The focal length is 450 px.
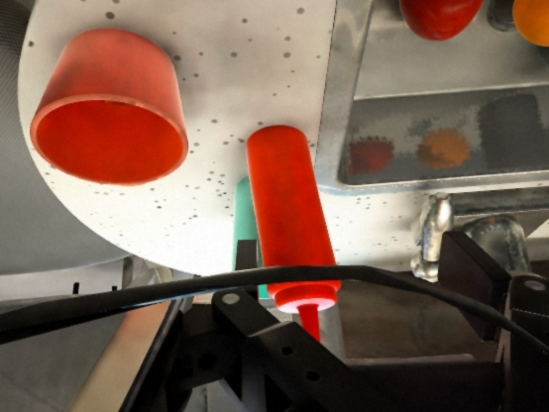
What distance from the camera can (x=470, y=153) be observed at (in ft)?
1.000

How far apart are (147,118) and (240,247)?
0.295 feet

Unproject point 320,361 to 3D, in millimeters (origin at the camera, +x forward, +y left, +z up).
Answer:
(88, -9, -31)

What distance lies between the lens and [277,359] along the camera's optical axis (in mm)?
90

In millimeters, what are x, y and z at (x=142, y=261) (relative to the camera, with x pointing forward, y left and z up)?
(637, 189, -80)

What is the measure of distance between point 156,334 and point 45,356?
58.2 cm

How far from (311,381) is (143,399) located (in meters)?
0.035

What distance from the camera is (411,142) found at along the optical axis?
1.010 feet

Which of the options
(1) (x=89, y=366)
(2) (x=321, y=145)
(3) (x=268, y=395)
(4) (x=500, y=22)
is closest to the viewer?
(3) (x=268, y=395)

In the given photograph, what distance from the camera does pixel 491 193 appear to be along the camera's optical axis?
1.048 feet

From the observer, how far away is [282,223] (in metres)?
0.209

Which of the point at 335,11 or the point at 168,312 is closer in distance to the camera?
the point at 168,312

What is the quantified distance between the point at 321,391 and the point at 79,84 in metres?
0.127

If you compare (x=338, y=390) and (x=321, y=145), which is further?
(x=321, y=145)

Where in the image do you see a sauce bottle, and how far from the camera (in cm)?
(284, 226), 20.8 cm

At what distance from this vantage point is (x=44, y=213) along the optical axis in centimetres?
46.8

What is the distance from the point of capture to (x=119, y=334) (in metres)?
0.098

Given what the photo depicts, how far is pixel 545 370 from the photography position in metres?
0.085
